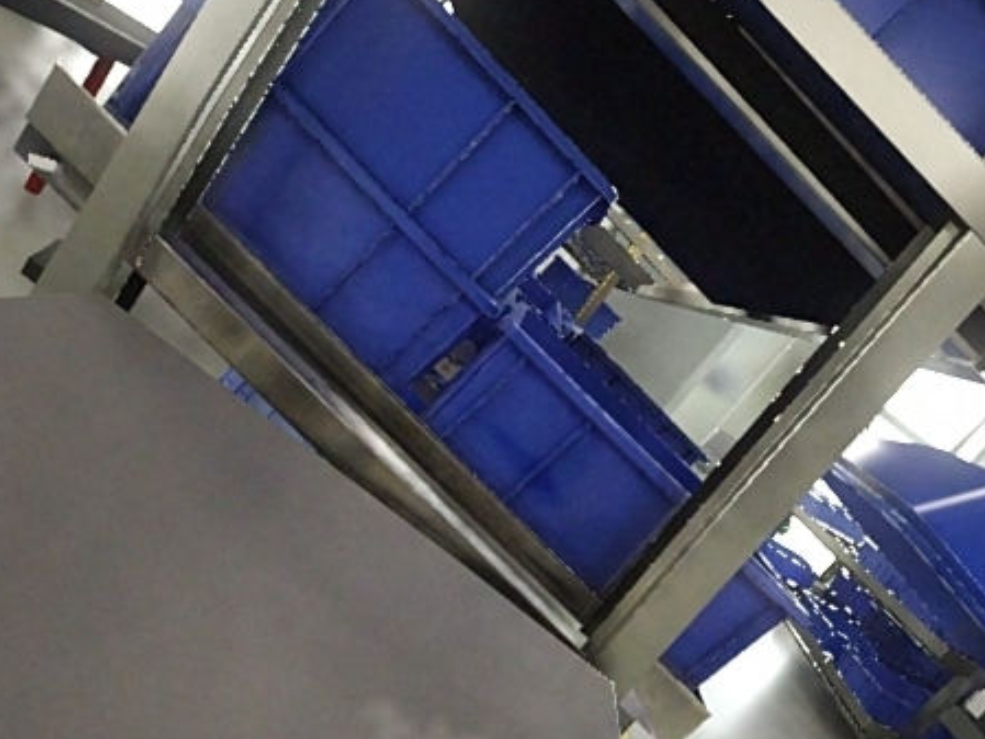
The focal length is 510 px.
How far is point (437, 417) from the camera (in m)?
0.560
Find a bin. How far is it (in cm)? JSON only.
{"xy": [439, 145], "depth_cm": 52.5}
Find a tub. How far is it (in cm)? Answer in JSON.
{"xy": [979, 560], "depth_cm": 46.3}
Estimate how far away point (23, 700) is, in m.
0.205
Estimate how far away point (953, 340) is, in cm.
49.4
